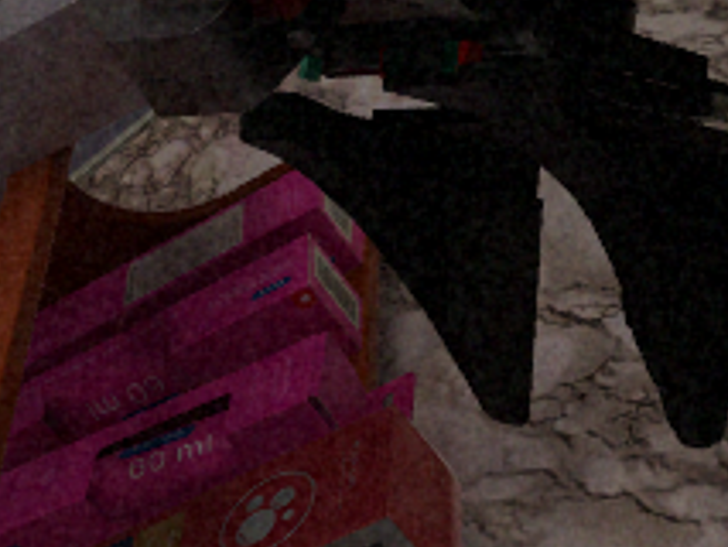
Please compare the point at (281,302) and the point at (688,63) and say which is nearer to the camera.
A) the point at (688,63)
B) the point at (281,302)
A
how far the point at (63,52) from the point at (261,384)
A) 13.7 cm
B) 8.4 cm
A
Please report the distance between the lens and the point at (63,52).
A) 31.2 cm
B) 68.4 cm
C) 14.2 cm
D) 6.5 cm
B
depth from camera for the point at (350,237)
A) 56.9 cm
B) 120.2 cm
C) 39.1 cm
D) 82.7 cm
D
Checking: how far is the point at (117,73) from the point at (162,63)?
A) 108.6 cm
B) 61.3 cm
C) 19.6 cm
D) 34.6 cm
C
